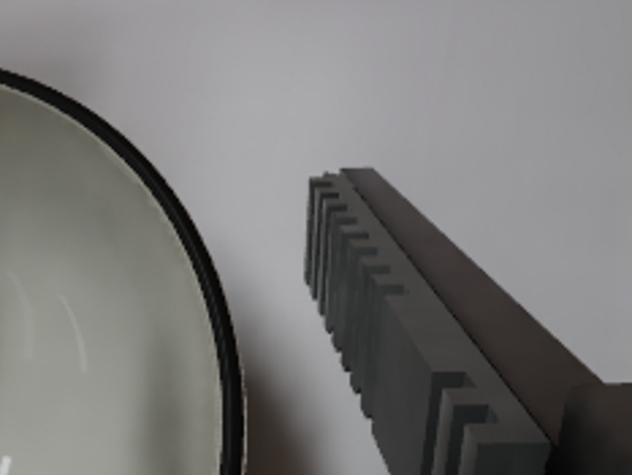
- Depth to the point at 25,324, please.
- 16.0 cm
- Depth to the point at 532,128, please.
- 18.7 cm
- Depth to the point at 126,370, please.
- 15.3 cm
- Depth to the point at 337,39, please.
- 19.5 cm
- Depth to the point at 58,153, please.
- 13.6 cm
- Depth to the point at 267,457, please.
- 16.6 cm
